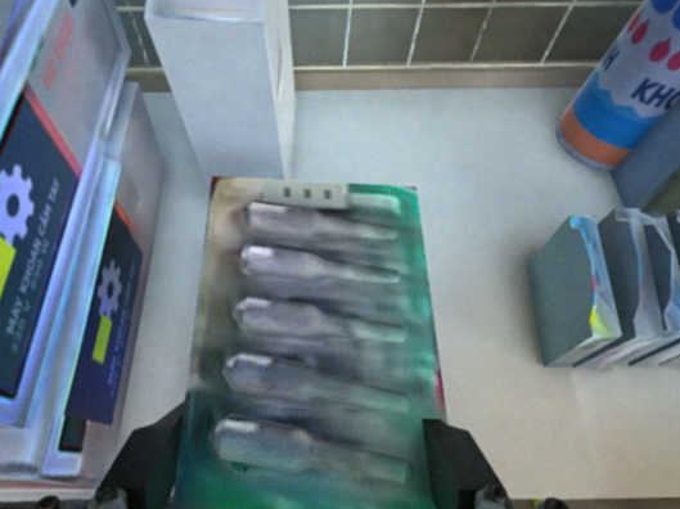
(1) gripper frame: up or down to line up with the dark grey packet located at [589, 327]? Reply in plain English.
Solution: In the tool frame, pointing straight at the dark grey packet located at [589, 327] requires the gripper to move up.
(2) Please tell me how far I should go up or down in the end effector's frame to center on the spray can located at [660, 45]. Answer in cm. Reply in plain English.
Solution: The up/down move of the end effector in its own frame that lines it up with the spray can located at [660, 45] is 16.1cm up.
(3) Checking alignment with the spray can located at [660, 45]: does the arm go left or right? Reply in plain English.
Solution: Horizontally, the spray can located at [660, 45] is offset from the gripper to the right.
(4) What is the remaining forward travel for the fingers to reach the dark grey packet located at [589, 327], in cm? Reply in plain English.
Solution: Measured along the approach axis, the fingertips are short of the dark grey packet located at [589, 327] by 3.1cm.
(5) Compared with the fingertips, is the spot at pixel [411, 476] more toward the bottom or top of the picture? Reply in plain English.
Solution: The spot at pixel [411, 476] is closer to the bottom edge than the fingertips.
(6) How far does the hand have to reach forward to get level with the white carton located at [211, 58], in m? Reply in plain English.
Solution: In the gripper's forward direction, the gap from the tips to the white carton located at [211, 58] measures 0.043m.
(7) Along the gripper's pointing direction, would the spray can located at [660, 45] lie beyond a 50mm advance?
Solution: yep
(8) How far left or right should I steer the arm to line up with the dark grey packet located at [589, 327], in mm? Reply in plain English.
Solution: The lateral shift required before the jaws line up with the dark grey packet located at [589, 327] is 140mm to the right.
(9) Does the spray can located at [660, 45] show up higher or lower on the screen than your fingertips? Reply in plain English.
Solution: The spray can located at [660, 45] is higher in the image.
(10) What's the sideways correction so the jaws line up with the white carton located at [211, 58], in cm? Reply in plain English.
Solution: Laterally, the white carton located at [211, 58] lies away from the gripper tips by 4.1cm to the left.
